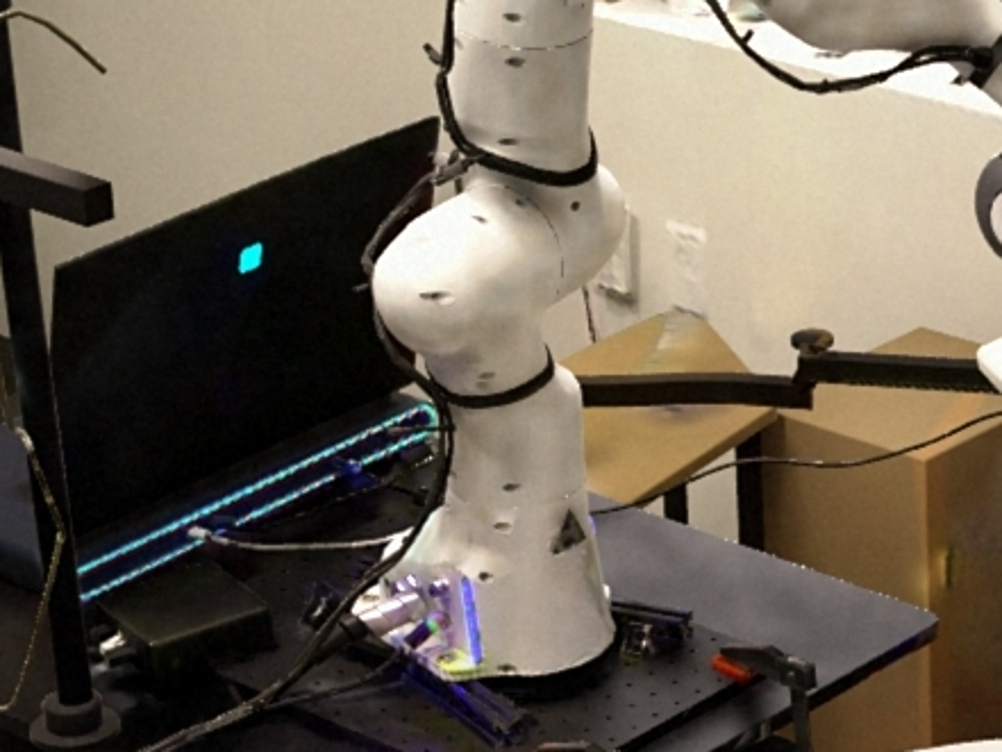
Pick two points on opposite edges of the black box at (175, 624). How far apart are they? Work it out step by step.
Real size ≈ 13.7 cm
Edges: (100, 650), (258, 597)
Size in pixels = √((258 − 100)² + (650 − 597)²) = 167 px
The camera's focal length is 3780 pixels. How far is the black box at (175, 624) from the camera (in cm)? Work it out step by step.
Distance from the camera = focal length × real size / size in pixels = 3780 × 13.7 / 167 = 310.1 cm
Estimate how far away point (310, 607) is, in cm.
314.9
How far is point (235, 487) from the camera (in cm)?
335.3
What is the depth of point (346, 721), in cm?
299.0
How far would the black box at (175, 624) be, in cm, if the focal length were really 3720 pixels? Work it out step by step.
Distance from the camera = focal length × real size / size in pixels = 3720 × 13.7 / 167 = 305.2 cm
